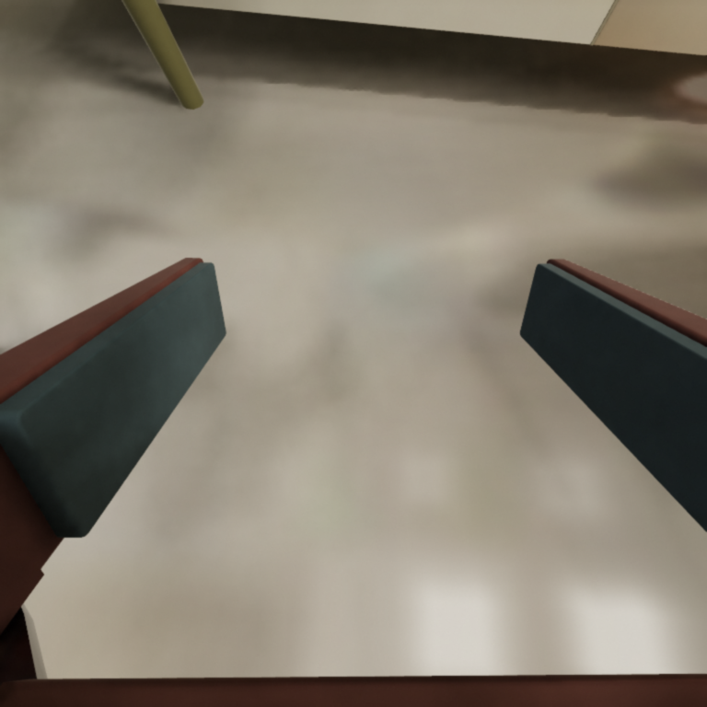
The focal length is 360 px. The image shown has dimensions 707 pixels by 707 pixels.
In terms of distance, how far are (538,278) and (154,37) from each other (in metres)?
0.390

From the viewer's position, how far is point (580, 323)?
0.071 m

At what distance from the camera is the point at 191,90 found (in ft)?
1.183

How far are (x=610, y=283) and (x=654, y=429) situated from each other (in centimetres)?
3.1

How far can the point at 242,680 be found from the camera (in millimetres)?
17

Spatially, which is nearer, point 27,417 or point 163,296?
point 27,417

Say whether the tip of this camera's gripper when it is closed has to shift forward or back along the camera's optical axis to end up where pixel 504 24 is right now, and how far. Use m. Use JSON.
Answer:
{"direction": "forward", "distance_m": 0.197}

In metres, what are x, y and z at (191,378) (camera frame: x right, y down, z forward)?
(-0.034, 0.005, 0.075)

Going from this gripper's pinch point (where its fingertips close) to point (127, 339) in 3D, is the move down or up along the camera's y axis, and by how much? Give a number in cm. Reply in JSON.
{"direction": "down", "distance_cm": 1.8}

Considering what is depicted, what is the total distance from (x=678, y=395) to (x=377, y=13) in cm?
38.4

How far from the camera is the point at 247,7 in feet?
1.005

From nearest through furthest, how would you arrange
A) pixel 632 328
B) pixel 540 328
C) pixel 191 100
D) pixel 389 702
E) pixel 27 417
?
1. pixel 389 702
2. pixel 27 417
3. pixel 632 328
4. pixel 540 328
5. pixel 191 100

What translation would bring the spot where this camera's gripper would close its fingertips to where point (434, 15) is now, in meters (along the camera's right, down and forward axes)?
(0.062, -0.260, 0.195)

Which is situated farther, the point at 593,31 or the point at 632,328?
the point at 593,31

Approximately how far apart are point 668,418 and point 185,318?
8.3 centimetres

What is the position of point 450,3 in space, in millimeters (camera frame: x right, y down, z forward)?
(78, -282, 291)

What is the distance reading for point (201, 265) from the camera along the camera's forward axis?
0.084m

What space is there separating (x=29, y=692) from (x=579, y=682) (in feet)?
0.082

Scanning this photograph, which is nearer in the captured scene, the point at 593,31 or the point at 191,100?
the point at 593,31

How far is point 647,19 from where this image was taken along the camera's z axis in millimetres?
290

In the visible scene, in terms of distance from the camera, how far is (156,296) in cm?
6.5

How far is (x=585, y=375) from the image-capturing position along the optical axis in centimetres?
7.0

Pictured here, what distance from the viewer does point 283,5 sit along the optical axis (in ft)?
0.992

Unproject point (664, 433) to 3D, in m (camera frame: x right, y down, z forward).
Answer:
(0.045, 0.012, 0.052)

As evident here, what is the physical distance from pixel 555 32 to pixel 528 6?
1.31 inches

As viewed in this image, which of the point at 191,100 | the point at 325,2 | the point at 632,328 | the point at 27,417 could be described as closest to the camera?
the point at 27,417

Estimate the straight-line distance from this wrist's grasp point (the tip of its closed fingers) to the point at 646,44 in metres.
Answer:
0.395
